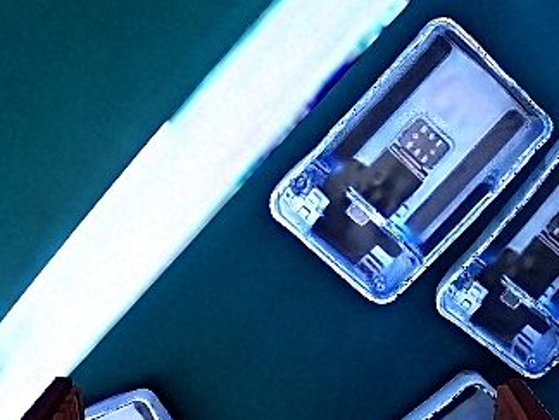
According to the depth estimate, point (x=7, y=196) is two hundred seventy-four millimetres from the camera.
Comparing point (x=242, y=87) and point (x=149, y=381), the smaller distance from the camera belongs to point (x=242, y=87).
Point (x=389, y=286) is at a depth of two hundred sixty-four millimetres.
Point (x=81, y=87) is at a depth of two hundred sixty millimetres.
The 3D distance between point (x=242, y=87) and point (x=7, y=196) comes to one hundred fifteen millimetres.
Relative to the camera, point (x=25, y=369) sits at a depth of two hundred ninety-one millimetres.
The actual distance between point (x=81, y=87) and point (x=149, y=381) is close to one hundred thirty-four millimetres.
